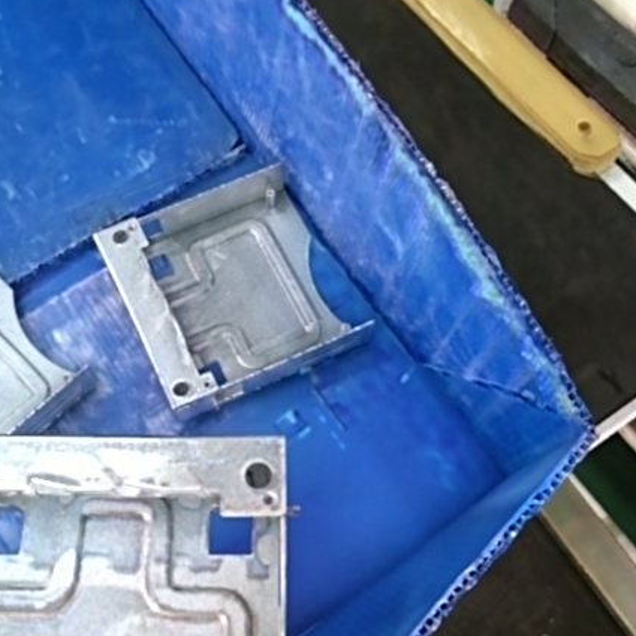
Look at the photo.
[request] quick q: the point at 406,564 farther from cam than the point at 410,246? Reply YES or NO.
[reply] NO
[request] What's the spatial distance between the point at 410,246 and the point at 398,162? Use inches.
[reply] 1.4 inches
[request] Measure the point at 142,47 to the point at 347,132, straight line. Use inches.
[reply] 6.8 inches
